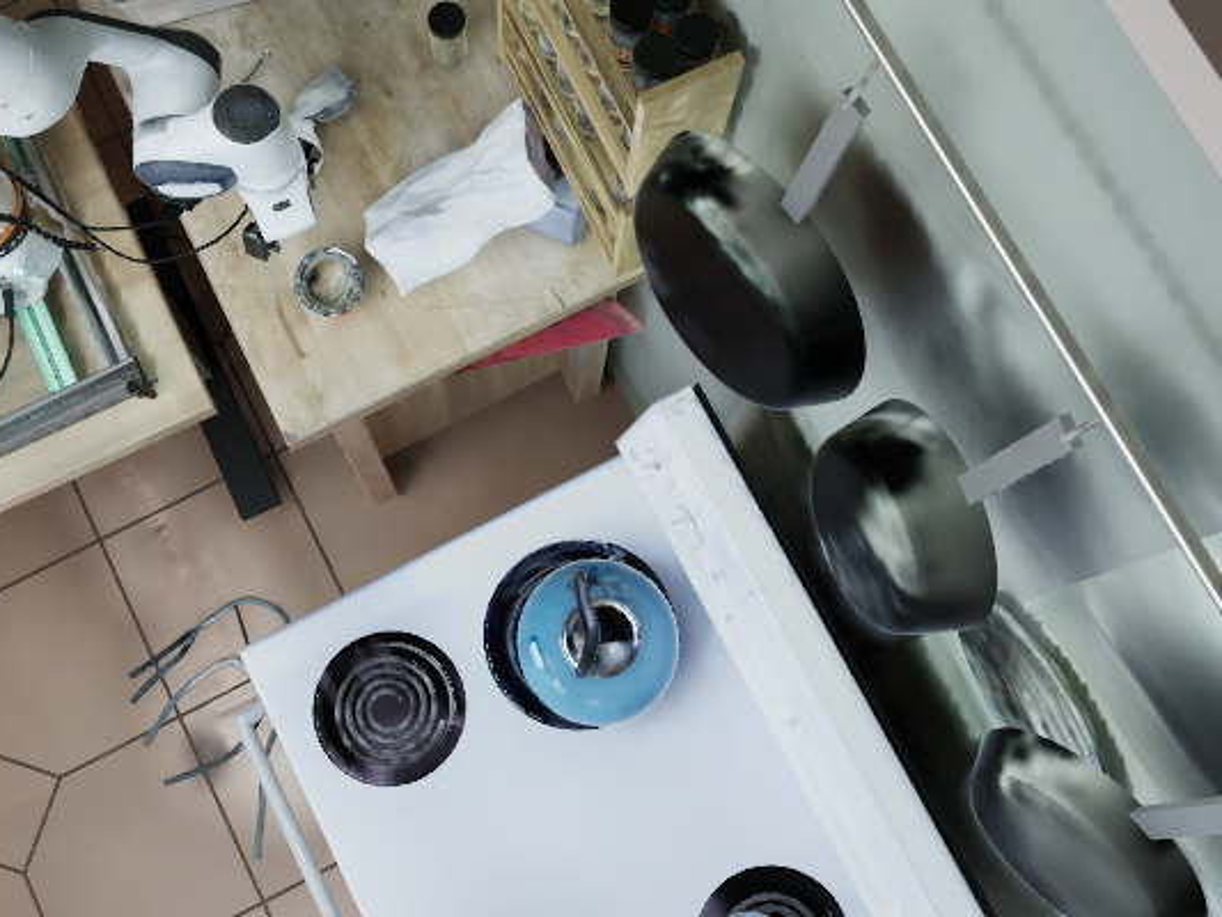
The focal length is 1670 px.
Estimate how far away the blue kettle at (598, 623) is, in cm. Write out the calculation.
Actual size ≈ 19.6 cm
Edge pixels: (598, 559), (598, 726)
Size in pixels = 726 - 559 = 167 px
Distance = focal length × actual size / size in pixels = 1670 × 19.6 / 167 = 196.0 cm
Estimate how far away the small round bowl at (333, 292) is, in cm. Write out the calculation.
Actual size ≈ 8.9 cm
Edge pixels: (294, 281), (363, 281)
Size in pixels = 363 - 294 = 69 px
Distance = focal length × actual size / size in pixels = 1670 × 8.9 / 69 = 215.4 cm
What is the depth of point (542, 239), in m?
2.192
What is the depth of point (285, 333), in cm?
216.9
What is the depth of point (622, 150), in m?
1.650
